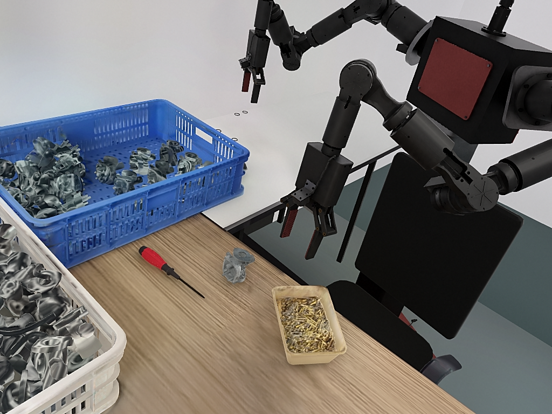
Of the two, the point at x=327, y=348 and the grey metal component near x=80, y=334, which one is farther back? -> Comparing how far the point at x=327, y=348 and the grey metal component near x=80, y=334 are from the camera, the farther is the point at x=327, y=348.
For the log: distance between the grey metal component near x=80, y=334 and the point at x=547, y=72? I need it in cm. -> The 3D distance between the grey metal component near x=80, y=334 and the point at x=547, y=72 comes to 116.5 centimetres.
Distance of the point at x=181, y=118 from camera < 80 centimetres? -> no
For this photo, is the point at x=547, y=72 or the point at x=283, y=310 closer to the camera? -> Of the two, the point at x=547, y=72 and the point at x=283, y=310, the one nearest the camera is the point at x=283, y=310.
